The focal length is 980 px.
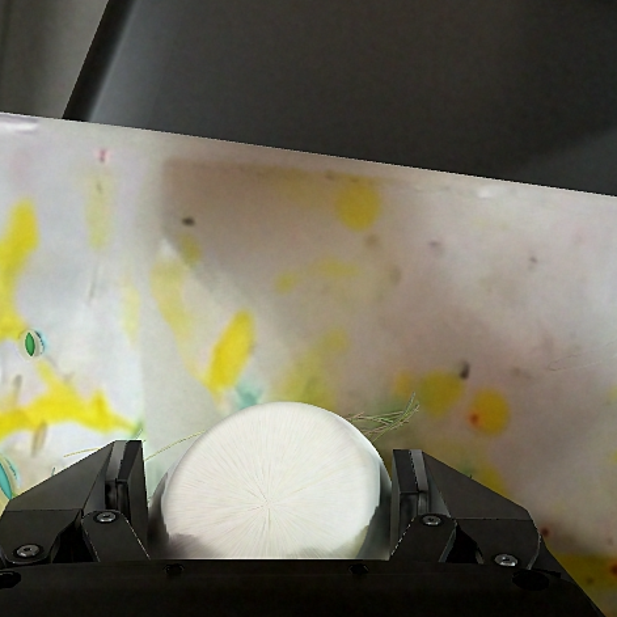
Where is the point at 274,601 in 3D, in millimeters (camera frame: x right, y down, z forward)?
(-4, 32, 106)

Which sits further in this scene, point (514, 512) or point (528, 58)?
point (528, 58)

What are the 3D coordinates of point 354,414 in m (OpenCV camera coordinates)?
(0.012, 0.029, 0.269)

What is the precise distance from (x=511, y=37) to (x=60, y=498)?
450 millimetres

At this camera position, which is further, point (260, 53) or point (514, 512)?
point (260, 53)

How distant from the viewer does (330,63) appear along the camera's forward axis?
0.547 metres

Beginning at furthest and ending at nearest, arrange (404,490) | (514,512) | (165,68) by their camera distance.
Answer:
(165,68) > (404,490) > (514,512)

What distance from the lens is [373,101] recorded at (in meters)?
0.548

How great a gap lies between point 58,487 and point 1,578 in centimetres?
6.4

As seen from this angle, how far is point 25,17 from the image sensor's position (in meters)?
0.795

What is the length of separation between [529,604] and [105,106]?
1.571 feet

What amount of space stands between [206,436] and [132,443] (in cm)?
2.7

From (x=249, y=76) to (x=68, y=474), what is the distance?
396 mm

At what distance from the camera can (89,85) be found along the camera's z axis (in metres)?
0.546

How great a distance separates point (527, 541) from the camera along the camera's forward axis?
6.24 inches

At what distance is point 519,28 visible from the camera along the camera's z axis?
551 mm

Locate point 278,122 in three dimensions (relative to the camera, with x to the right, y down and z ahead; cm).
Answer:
(-1.7, -10.3, 54.6)

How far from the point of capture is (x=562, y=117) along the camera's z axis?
1.807ft

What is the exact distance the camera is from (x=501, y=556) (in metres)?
0.153

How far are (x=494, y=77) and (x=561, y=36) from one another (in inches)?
1.70

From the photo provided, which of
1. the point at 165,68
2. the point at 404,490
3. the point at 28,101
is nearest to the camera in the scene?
the point at 404,490

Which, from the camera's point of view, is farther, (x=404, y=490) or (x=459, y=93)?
(x=459, y=93)

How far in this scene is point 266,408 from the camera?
0.188m
